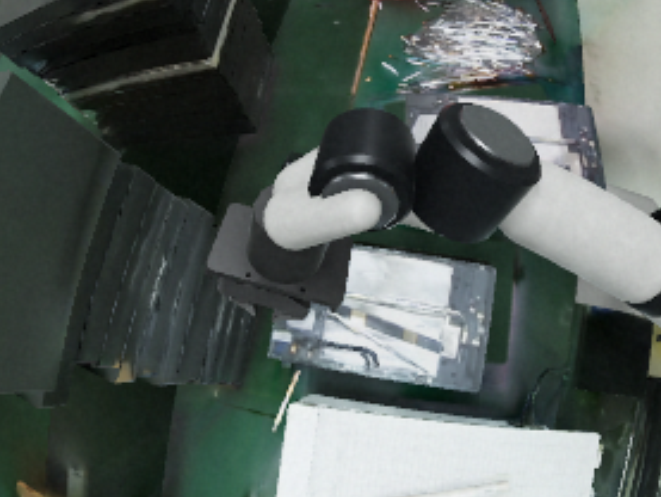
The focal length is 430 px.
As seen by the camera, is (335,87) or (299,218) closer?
(299,218)

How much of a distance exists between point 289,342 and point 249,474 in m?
0.191

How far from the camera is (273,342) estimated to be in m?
0.493

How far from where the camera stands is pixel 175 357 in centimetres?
36.0

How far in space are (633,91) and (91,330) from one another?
1.826 m

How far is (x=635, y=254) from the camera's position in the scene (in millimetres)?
212

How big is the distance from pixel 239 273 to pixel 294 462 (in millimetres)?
204

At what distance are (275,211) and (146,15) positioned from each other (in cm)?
28.0

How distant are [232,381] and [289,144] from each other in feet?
1.091

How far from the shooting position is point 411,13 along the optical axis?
63.9 centimetres

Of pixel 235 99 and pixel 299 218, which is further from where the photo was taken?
pixel 235 99

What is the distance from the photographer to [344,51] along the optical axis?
0.635m

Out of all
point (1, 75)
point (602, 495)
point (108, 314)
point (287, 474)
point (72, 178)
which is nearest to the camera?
point (1, 75)

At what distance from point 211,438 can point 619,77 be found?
1788 mm

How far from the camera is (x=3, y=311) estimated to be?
0.177 meters

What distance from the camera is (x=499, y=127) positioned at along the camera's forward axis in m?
0.211

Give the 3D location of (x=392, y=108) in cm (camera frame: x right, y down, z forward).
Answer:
(8.6, -20.3, 59.4)

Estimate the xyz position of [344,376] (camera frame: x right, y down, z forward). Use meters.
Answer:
(0.017, 0.156, 0.510)

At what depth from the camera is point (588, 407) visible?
491 millimetres

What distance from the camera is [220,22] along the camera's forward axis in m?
0.456

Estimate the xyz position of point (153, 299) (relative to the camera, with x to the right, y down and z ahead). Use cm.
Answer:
(-14.3, 3.8, 32.6)

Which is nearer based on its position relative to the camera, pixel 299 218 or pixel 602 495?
pixel 299 218

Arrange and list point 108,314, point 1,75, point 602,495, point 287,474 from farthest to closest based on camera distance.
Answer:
point 602,495, point 287,474, point 108,314, point 1,75
